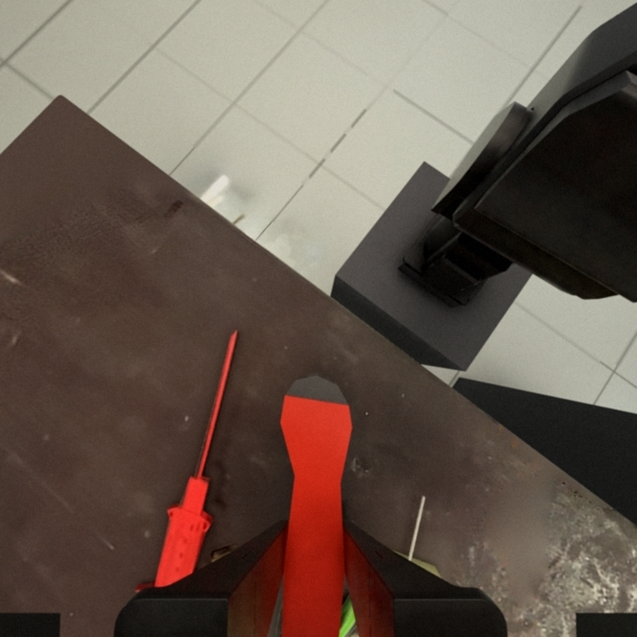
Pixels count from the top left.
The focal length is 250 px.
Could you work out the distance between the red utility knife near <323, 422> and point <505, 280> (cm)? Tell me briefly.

21.0 centimeters

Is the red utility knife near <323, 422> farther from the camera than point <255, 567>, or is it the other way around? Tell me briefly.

Probably the red utility knife near <323, 422>.

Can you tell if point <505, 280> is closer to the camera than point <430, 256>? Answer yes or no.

no

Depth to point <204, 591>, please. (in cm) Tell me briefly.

Maybe 6.6 centimeters.

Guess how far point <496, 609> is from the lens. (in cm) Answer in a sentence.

It's roughly 6.4 centimeters from the lens.

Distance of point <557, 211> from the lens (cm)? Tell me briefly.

8.1 centimeters from the camera.

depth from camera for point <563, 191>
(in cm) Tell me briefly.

7.7 centimeters.

